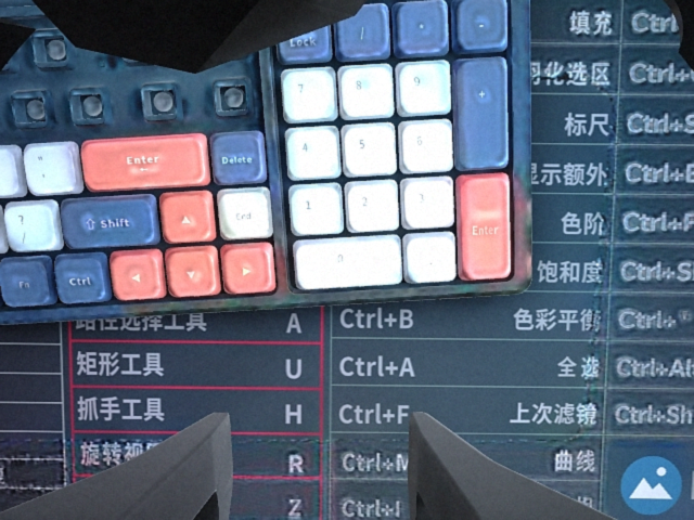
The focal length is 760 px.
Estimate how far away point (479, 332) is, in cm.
27.9
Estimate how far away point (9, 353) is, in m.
0.280
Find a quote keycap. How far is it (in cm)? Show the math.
Location: (46, 169)
Edge pixels: (24, 170), (81, 167)
Size in the image = √((81 − 24)² + (170 − 167)²) = 57 px
Real size ≈ 1.8 cm
Depth = focal length × real size ÷ size in the image = 760 × 1.8 ÷ 57 = 24.0 cm
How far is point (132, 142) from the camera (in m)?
0.247
